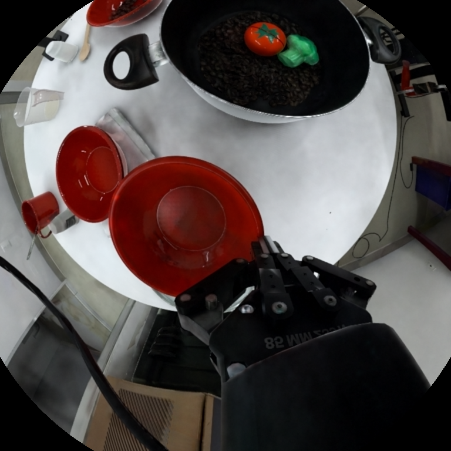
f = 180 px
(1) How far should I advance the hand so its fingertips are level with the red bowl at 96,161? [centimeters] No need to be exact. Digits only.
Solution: 13
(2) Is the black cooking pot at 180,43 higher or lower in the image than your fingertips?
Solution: higher
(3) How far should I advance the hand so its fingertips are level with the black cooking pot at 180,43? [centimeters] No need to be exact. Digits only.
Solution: 8
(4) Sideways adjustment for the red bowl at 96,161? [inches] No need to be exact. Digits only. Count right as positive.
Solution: -11
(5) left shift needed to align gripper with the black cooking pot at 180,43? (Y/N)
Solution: Y
